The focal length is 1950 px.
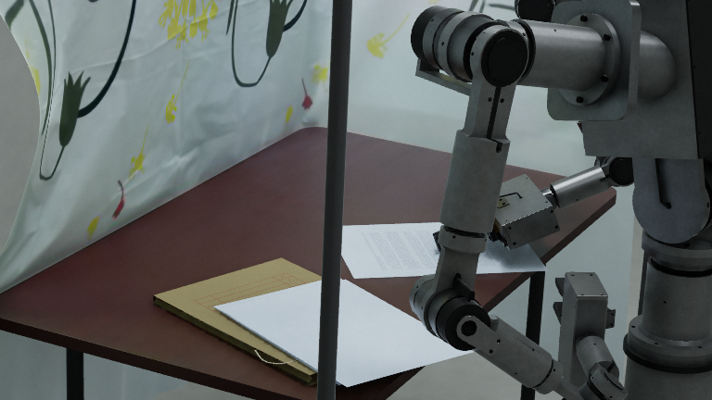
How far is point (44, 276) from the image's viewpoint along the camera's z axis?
281.9 cm

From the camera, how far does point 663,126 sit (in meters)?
2.55

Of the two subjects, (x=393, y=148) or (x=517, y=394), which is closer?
(x=393, y=148)

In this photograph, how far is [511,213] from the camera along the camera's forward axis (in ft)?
9.60

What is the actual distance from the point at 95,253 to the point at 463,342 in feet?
2.54

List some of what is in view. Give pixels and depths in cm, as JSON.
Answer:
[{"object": "brown paper file folder", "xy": [194, 306], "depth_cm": 270.9}]

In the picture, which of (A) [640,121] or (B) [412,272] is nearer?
(A) [640,121]

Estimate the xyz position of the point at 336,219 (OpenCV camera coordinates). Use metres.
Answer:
(-0.022, 0.023, 2.222)

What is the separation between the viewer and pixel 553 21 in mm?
2549

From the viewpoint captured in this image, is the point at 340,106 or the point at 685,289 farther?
the point at 685,289

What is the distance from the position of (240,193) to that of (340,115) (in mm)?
1014

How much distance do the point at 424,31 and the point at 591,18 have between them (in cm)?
23.0

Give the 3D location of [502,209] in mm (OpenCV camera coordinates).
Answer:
(222, 15, 2945)

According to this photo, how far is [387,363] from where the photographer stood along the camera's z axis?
8.329 feet

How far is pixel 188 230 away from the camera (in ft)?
9.89

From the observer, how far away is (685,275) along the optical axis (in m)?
2.80

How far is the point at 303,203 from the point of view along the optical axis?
10.323 feet

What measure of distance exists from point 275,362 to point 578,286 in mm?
436
